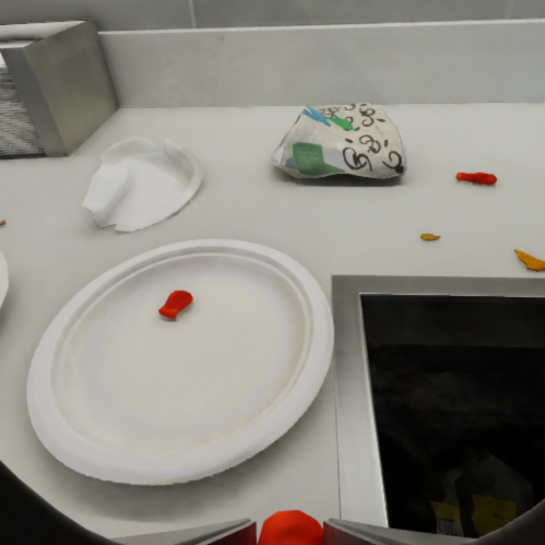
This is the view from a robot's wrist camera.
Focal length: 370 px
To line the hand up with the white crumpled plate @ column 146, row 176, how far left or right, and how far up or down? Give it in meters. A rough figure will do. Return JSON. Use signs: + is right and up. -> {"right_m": -0.14, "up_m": 0.08}
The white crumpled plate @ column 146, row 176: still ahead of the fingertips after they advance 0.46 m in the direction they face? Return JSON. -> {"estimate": false}
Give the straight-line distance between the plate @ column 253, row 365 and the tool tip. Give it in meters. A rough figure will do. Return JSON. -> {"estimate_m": 0.12}
